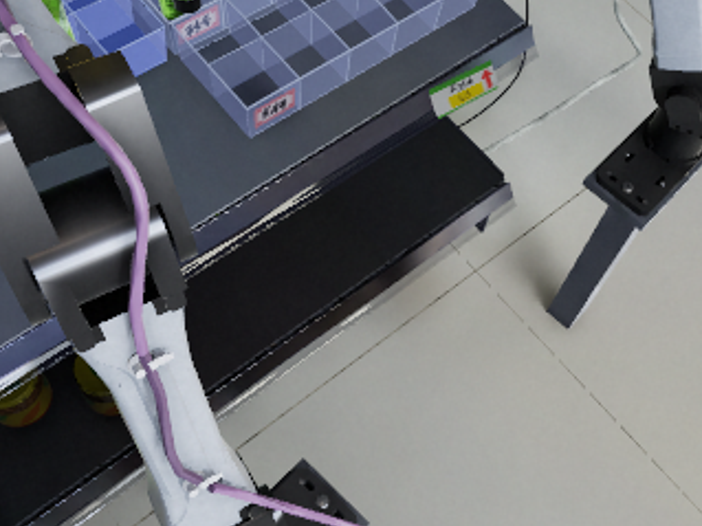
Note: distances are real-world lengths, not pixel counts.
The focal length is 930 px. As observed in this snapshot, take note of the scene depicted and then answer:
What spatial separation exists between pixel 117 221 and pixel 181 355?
98 mm

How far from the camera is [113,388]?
533mm

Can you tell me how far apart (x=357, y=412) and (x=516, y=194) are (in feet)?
1.453

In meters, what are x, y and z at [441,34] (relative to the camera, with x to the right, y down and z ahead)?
(0.102, -0.257, 1.028)

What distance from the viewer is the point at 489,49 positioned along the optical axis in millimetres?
1024

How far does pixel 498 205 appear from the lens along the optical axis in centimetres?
128.4

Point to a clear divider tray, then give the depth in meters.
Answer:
(251,49), 0.946 meters

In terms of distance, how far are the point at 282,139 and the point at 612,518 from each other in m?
0.698

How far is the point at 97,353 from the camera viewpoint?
0.512m

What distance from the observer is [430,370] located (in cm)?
132.5

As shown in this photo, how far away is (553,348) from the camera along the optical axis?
135.1 centimetres

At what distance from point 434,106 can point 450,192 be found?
0.897ft

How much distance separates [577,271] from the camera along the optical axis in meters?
1.242

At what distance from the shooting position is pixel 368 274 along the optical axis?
3.949 feet

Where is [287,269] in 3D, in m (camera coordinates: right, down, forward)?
(-0.079, 0.008, 1.201)
